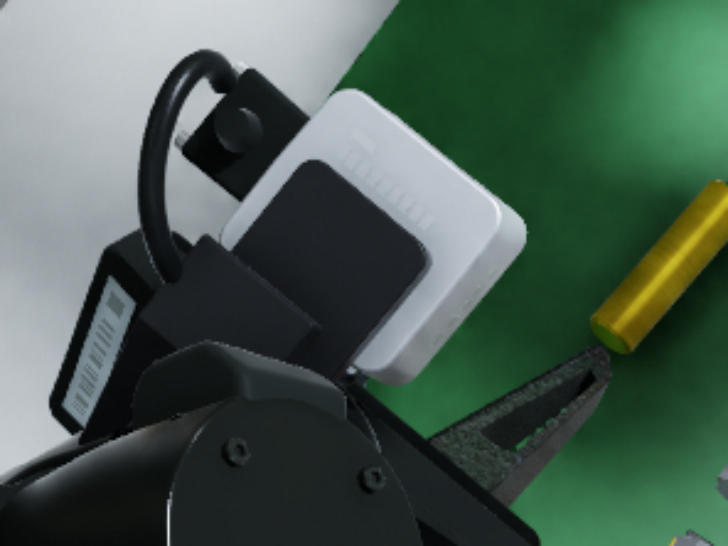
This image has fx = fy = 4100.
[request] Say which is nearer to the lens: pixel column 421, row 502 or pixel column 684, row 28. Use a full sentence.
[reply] Of pixel column 421, row 502 and pixel column 684, row 28, the camera is closer to pixel column 421, row 502.
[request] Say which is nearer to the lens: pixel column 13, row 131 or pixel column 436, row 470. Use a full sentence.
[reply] Of pixel column 13, row 131 and pixel column 436, row 470, the camera is closer to pixel column 436, row 470.
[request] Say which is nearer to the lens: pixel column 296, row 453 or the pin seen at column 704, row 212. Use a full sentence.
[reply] Of pixel column 296, row 453 and the pin seen at column 704, row 212, the camera is closer to pixel column 296, row 453.
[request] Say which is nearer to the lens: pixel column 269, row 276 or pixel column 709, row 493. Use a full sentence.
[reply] Of pixel column 269, row 276 and pixel column 709, row 493, the camera is closer to pixel column 269, row 276.
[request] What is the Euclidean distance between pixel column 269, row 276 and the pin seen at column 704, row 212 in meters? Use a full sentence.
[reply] In the real scene, pixel column 269, row 276 and the pin seen at column 704, row 212 are separated by 0.204 m, point to point.
